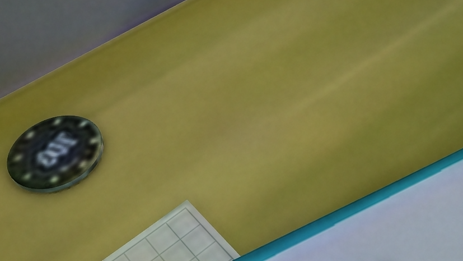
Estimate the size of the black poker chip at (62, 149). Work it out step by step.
Actual size ≈ 4.0 cm
Opposite edges: (10, 176), (100, 131)
Size in pixels = √((100 − 10)² + (176 − 131)²) = 101 px
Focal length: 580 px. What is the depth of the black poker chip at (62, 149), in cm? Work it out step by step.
Distance from the camera = focal length × actual size / size in pixels = 580 × 4.0 / 101 = 23.0 cm
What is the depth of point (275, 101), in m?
0.26
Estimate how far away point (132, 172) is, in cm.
23.6
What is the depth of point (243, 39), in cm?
28.9
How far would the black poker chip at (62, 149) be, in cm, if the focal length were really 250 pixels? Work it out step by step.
Distance from the camera = focal length × actual size / size in pixels = 250 × 4.0 / 101 = 9.9 cm
